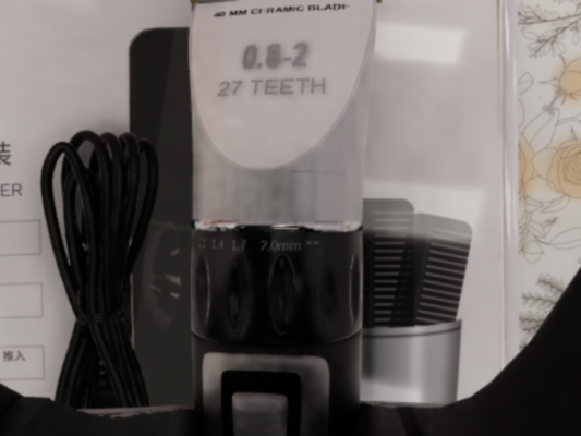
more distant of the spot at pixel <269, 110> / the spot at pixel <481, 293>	The spot at pixel <481, 293>.
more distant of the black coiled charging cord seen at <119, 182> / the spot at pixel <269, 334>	The black coiled charging cord seen at <119, 182>.
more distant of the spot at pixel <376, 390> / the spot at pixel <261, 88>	The spot at pixel <376, 390>.
